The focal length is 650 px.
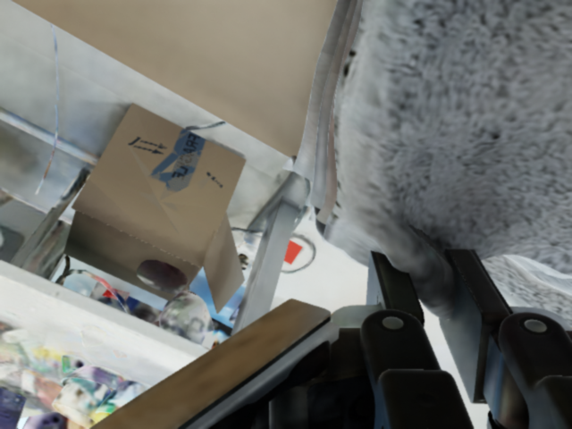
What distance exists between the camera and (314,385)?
0.114 m

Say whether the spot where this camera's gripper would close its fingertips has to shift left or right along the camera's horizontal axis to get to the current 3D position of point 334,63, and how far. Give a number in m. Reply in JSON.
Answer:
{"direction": "left", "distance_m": 0.024}

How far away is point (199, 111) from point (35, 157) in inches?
24.90

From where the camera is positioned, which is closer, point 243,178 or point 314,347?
point 314,347

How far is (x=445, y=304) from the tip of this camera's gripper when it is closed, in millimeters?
17

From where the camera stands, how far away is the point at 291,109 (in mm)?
241

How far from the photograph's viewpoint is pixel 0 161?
1.938 m

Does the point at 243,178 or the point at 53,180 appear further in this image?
the point at 53,180

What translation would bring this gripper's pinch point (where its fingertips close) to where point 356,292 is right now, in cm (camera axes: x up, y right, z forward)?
(-22.1, 17.9, 180.9)

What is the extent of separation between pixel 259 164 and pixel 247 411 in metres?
1.526

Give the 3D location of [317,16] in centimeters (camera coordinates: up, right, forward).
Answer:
(6.2, 1.0, 20.4)

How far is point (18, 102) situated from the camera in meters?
1.685

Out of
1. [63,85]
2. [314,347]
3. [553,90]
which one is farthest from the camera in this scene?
[63,85]

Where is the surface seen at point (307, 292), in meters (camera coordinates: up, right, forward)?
(-0.248, 0.070, 2.058)

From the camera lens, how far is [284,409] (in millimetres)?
118

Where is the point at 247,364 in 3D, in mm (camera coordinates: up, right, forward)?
(-24, -6, 103)

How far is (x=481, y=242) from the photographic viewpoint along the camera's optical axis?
0.567 feet

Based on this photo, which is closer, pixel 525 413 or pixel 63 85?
pixel 525 413

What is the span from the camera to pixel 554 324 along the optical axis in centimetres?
12.3

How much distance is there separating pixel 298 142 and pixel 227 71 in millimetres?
40

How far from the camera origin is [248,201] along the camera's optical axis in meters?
1.754

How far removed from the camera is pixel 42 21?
142.8 cm

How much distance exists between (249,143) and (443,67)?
56.68 inches

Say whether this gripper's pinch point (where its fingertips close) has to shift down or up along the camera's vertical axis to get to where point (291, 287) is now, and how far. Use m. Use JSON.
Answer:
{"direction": "down", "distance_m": 0.214}

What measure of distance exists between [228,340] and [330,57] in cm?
7.9

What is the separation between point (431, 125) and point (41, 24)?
57.92 inches

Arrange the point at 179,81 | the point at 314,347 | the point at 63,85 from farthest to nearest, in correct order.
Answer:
the point at 63,85 > the point at 179,81 > the point at 314,347
